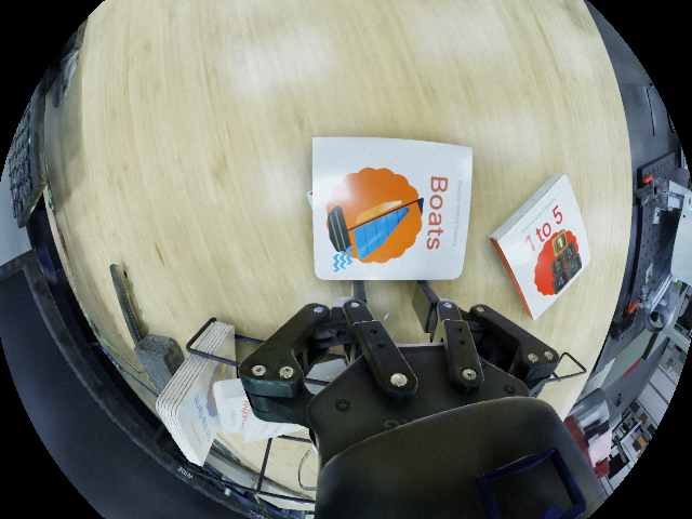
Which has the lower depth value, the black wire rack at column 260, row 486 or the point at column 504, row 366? That's the point at column 504, row 366.
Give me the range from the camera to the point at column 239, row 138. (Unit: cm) It's 14.2 centimetres away.
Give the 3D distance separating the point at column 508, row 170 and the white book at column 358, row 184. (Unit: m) About 0.116 metres.
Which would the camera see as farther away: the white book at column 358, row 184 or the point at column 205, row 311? The point at column 205, row 311 is farther.
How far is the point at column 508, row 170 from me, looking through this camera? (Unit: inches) About 5.7 inches.
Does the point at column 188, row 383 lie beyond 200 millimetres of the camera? No.
